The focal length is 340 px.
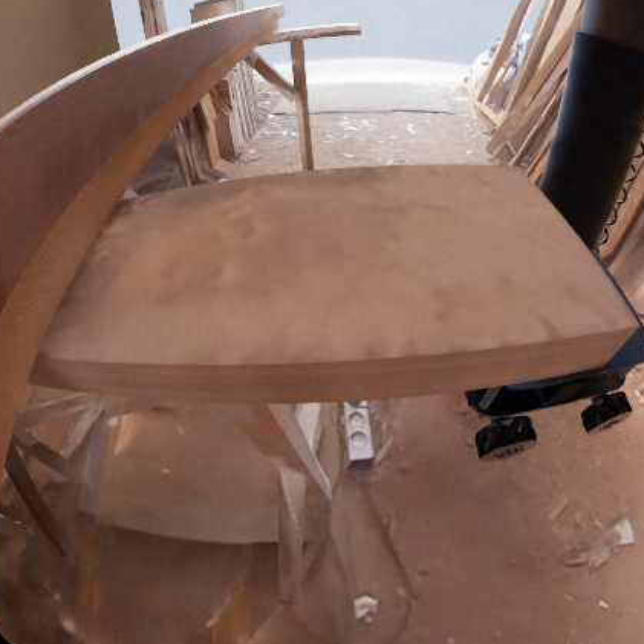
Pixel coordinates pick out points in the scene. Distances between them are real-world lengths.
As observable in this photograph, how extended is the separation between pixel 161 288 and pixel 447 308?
4.68 inches

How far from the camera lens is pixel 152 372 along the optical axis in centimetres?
12.3

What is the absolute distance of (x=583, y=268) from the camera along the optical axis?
119 mm

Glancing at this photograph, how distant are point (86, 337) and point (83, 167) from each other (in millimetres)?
74

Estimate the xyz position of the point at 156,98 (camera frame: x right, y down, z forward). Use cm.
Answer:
(-11.2, -13.9, 17.1)

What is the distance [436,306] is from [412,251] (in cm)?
3.0

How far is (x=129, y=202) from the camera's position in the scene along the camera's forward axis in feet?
0.634

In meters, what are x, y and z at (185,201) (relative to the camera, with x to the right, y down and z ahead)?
(-0.081, -0.068, 0.182)

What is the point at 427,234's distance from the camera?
141 mm

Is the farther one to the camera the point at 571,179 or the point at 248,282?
the point at 571,179

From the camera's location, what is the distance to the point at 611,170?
360 millimetres

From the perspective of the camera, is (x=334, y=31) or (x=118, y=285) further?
(x=334, y=31)

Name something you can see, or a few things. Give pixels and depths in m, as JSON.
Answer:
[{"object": "wooden board", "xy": [147, 323], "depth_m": 0.129}, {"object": "white power strip", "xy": [366, 453], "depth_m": 0.762}]

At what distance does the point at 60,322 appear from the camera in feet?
0.447

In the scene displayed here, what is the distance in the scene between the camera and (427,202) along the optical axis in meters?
0.155

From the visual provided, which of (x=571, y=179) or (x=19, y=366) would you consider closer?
(x=19, y=366)

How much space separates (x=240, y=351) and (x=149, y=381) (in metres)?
0.049

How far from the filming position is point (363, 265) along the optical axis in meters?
0.134
